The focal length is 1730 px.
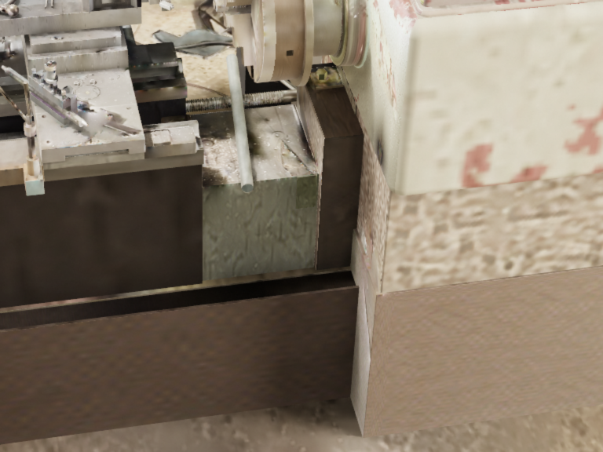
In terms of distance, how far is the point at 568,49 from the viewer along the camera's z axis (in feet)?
12.198

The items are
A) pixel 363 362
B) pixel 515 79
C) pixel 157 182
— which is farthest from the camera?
pixel 363 362

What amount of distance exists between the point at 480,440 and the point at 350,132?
93.7cm

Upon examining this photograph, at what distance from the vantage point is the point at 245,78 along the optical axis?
5039 millimetres

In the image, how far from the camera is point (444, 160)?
12.652 ft

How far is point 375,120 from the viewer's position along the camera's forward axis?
12.974 feet

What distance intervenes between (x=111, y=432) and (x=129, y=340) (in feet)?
1.068

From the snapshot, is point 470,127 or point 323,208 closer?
point 470,127

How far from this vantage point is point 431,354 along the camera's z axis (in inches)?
170.50

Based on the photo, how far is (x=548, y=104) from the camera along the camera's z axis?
3.811m

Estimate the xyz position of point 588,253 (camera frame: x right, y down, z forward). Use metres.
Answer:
(0.700, 0.066, 4.213)

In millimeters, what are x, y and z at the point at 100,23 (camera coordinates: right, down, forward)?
(-473, -476, 4055)

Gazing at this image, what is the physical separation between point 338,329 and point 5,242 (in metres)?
0.885

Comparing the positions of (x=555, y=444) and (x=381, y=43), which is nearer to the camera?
(x=381, y=43)

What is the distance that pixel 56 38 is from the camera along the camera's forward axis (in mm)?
4031

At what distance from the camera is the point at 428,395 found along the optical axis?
443.4cm

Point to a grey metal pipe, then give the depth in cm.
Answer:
[246,159], 417.1 cm

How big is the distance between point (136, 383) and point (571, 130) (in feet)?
4.257
